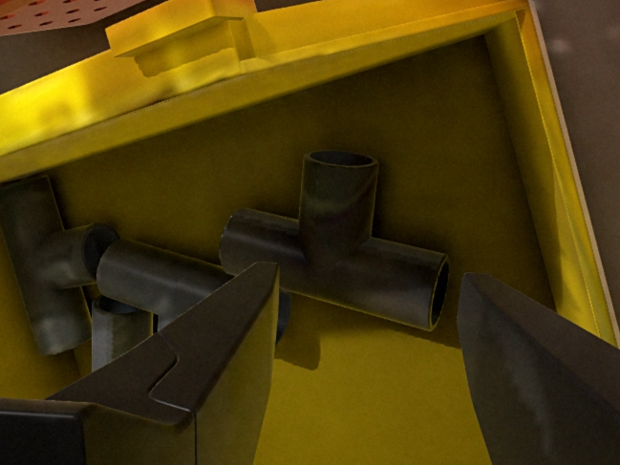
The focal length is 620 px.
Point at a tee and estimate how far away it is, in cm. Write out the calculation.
Location: (330, 218)
Opposite edges: (323, 301), (365, 154)
Apparent size = √((365 − 323)² + (301 − 154)²) = 153 px
True size ≈ 4.4 cm
Depth = focal length × true size ÷ apparent size = 620 × 4.4 ÷ 153 = 17.8 cm
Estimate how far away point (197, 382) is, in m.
0.064
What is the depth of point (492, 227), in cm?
17.1
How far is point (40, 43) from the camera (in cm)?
23.7
